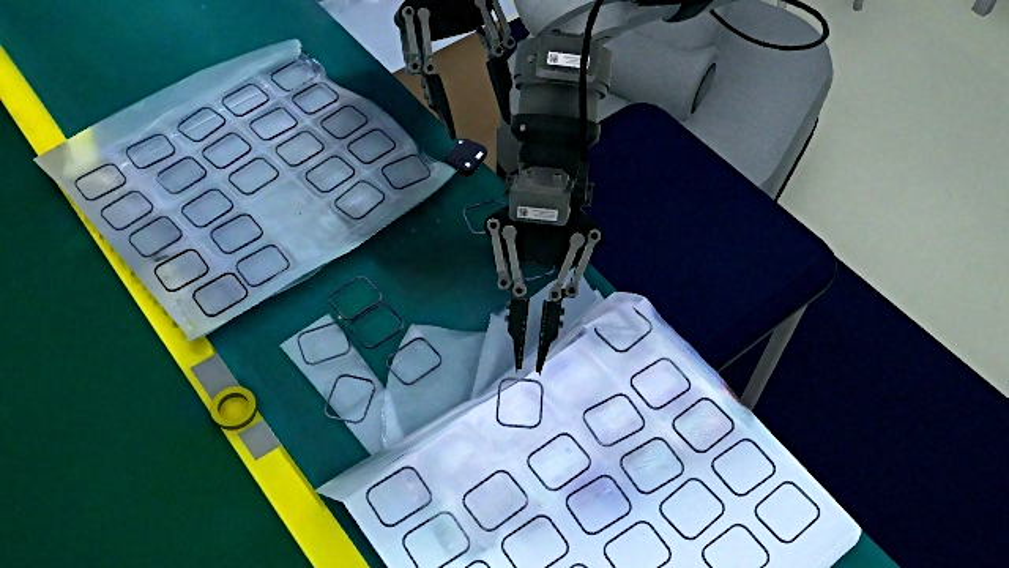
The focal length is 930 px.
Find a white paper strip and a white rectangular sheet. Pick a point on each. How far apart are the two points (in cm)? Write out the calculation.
White paper strip: at (352, 362), depth ~ 82.0 cm
White rectangular sheet: at (289, 202), depth ~ 90.7 cm
Offset in the image plane ~ 16.7 cm
Depth offset = 90.7 - 82.0 = 8.7 cm
Total distance = sqrt(offset in the image plane**2 + depth offset**2) = sqrt(16.7**2 + 8.7**2) = 18.8 cm
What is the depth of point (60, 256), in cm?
88.4
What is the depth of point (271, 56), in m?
1.014
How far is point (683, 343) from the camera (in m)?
0.775
